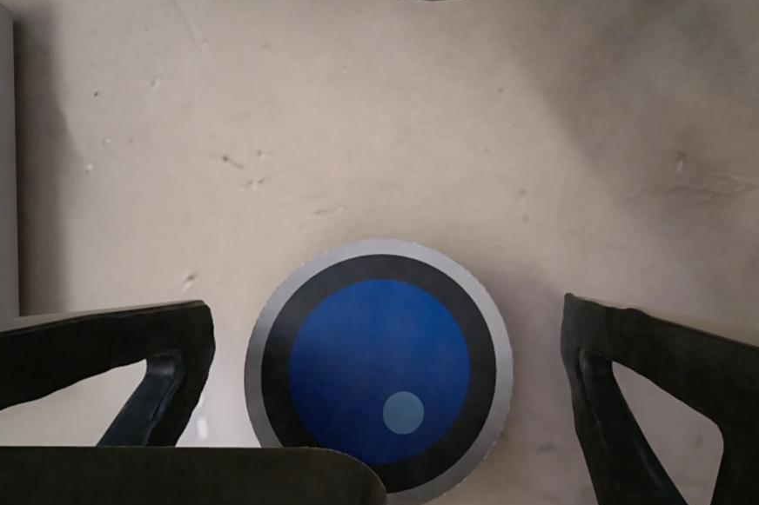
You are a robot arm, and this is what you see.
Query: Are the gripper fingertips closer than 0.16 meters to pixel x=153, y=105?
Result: Yes.
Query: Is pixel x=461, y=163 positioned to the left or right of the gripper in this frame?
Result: Hmm, right.
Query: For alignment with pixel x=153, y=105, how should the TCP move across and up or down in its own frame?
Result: Move the gripper 0.084 meters to the left and 0.043 meters up.
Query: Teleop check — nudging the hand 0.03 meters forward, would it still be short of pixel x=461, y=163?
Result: Yes.
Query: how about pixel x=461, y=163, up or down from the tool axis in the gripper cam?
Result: Shift up, then it points at pixel x=461, y=163.
